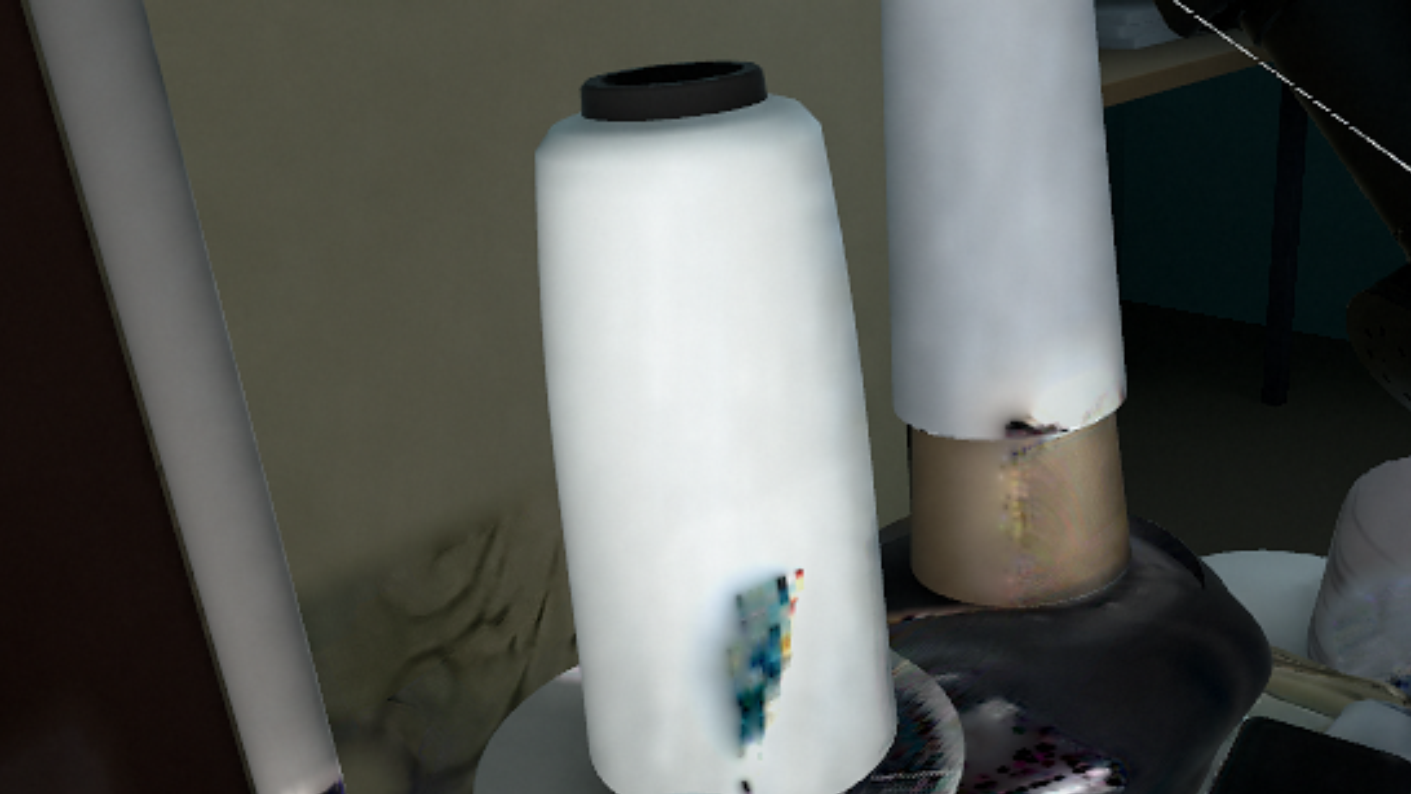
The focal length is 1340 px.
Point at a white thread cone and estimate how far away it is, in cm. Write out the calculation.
Pixel: (683, 593)
Edge pixels: (555, 467), (868, 434)
Apparent span = sqrt((868 - 555)**2 + (467 - 434)**2) = 315 px
True span ~ 6.9 cm
Depth = focal length * true span / apparent span = 1340 * 6.9 / 315 = 29.4 cm
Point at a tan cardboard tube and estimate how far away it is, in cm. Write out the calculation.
Pixel: (1050, 515)
Edge pixels: (912, 521), (1126, 504)
Apparent span = sqrt((1126 - 912)**2 + (521 - 504)**2) = 215 px
True span ~ 6.5 cm
Depth = focal length * true span / apparent span = 1340 * 6.5 / 215 = 40.5 cm
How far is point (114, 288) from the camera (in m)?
0.206
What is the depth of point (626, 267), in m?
0.261
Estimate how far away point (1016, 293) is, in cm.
36.8
